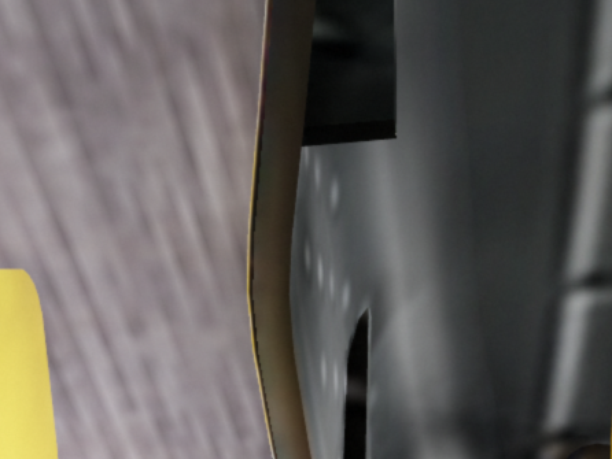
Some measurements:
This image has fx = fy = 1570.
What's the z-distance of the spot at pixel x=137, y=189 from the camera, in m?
0.106 m

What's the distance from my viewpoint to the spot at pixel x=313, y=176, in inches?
3.4 in

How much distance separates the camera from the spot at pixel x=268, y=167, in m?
0.068 m

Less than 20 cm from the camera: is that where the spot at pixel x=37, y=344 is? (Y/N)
Y

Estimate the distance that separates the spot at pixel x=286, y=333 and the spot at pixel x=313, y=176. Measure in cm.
1.5 cm

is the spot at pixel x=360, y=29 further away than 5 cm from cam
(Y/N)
Y

